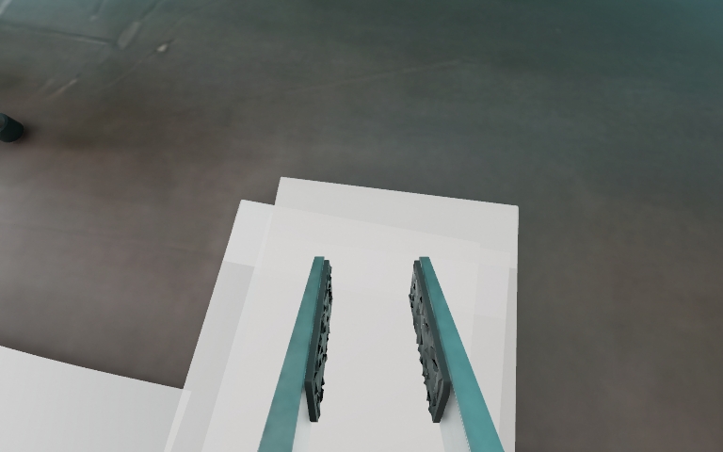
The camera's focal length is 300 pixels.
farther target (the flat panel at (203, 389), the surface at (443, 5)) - The surface at (443, 5)
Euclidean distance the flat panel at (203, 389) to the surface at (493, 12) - 30.7 cm
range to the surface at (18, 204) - 18.2 cm
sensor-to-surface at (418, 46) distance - 21.5 cm
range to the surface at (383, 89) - 20.5 cm
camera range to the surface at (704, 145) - 19.4 cm
